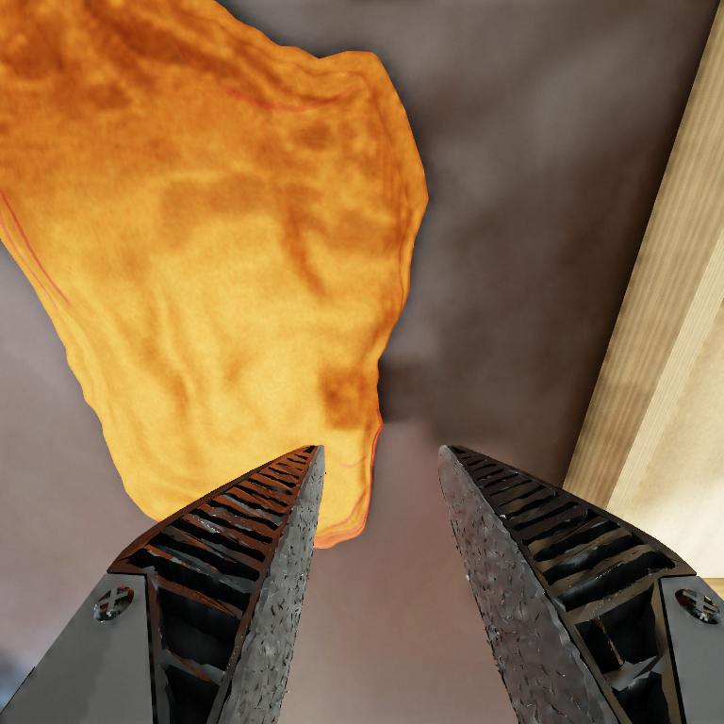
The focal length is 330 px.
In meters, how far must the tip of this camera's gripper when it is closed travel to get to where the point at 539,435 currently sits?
0.081

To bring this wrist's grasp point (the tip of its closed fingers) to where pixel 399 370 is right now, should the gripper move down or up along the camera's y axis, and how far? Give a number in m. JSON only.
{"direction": "up", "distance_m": 0.025}

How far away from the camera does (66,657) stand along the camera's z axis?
4.0 cm

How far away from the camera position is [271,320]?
11.5cm

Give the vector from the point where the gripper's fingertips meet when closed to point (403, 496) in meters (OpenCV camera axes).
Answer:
(0.014, 0.037, 0.057)

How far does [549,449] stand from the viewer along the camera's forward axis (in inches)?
5.69

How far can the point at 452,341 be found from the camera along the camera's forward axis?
0.407ft

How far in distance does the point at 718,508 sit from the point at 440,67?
209 millimetres

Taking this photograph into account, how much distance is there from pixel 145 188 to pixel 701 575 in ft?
0.965

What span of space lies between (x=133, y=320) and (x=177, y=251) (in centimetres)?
3.2

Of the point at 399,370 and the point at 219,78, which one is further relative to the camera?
the point at 399,370

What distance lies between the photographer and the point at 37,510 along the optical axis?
169 mm

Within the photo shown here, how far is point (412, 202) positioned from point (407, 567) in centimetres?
18.1

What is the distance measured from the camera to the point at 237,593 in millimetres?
49

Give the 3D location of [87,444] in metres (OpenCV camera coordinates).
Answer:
(-0.125, 0.038, 0.149)

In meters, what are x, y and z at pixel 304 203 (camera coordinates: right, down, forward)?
(-0.018, -0.048, 0.099)

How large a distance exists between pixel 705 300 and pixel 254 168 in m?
0.132

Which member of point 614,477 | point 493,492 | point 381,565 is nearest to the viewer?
point 493,492

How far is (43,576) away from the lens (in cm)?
19.2

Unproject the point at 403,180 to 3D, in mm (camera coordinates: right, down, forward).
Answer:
(13, -55, 99)

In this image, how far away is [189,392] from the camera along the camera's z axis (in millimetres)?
131

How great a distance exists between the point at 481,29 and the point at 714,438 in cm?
16.7

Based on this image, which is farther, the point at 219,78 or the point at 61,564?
the point at 61,564

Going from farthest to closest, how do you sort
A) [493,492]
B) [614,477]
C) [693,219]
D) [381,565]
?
[381,565]
[614,477]
[693,219]
[493,492]

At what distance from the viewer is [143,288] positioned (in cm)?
11.2

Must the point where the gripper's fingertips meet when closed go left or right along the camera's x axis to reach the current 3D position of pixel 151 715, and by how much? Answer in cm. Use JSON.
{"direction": "left", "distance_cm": 2.9}

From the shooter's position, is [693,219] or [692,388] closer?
[693,219]
